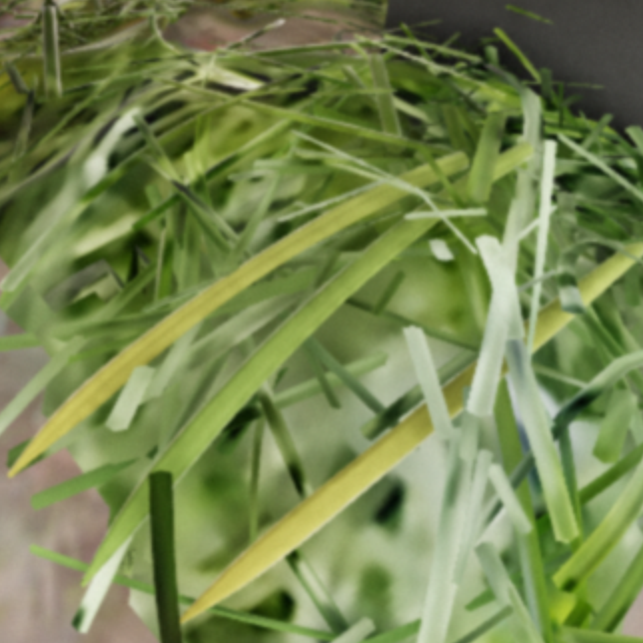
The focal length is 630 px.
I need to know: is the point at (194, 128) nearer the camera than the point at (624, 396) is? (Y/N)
N
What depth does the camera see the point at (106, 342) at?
approx. 15cm
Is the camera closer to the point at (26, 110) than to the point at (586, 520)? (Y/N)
N
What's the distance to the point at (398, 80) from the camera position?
approx. 23cm
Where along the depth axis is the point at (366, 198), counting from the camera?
approx. 16cm
